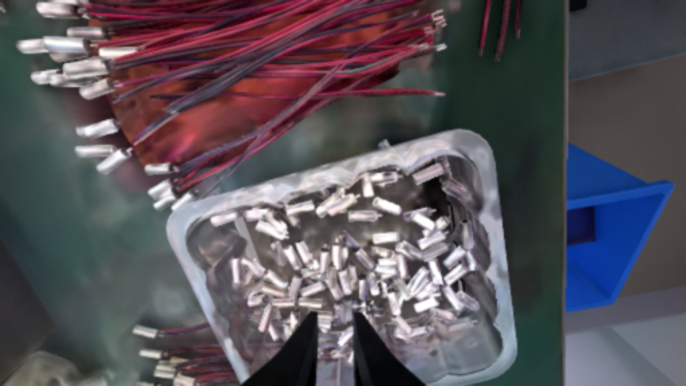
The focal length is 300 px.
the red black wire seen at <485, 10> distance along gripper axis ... 5.9 cm
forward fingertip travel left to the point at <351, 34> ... 6.0 cm
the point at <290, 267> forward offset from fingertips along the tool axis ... 6.1 cm
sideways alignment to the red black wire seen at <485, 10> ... 6.5 cm to the right
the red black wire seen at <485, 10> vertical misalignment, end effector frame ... 11.5 cm up
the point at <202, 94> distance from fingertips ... 10.6 cm
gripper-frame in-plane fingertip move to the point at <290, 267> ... 2.7 cm to the left; 1.3 cm down
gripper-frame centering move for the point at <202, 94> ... 5.5 cm to the left; 8.0 cm up
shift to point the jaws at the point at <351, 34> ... 0.7 cm to the right; 10.5 cm up
